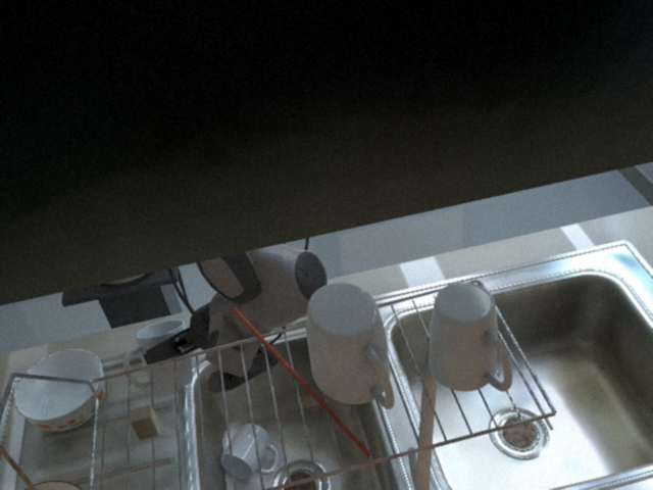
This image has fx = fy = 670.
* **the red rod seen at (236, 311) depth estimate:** 83.9 cm.
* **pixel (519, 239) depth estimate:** 134.8 cm.
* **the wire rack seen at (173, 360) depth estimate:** 79.9 cm.
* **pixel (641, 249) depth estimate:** 128.8 cm.
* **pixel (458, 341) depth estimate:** 67.1 cm.
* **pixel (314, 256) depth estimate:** 90.0 cm.
